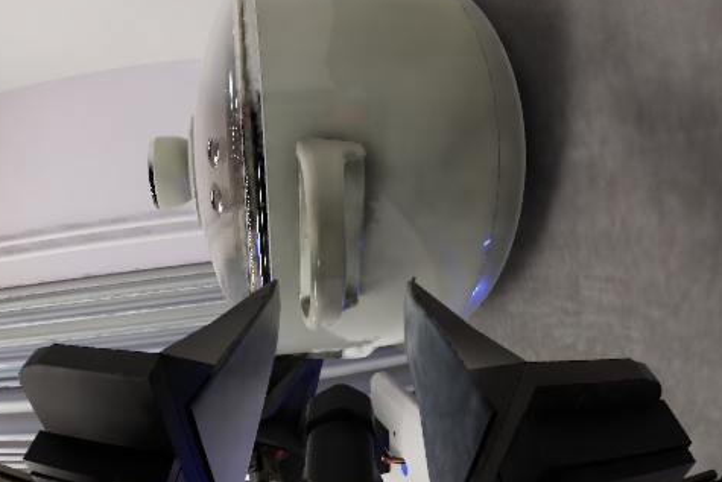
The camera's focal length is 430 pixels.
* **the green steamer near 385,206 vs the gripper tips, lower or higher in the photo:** higher
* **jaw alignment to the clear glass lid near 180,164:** left by 3.7 inches / up by 0.7 inches
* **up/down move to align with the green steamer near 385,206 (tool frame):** up by 0.7 inches
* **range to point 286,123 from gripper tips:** 2.5 inches
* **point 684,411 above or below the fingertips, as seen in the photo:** below
